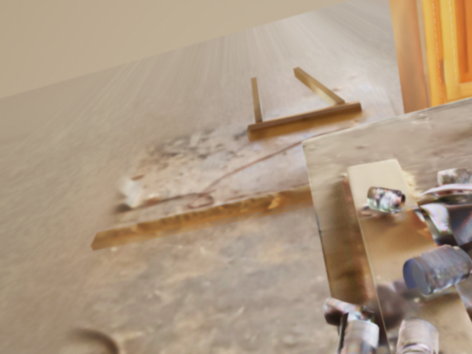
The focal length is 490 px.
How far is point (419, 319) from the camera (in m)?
0.242
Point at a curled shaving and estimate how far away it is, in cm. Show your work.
Location: (447, 265)
Endpoints: (405, 282), (468, 256)
Size in pixels = sqrt((468 - 405)^2 + (282 - 256)^2) = 68 px
True size ≈ 3.9 cm
Depth = focal length * true size / size in pixels = 490 * 3.9 / 68 = 28.1 cm
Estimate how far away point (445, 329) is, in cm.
25.5
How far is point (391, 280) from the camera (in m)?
0.298
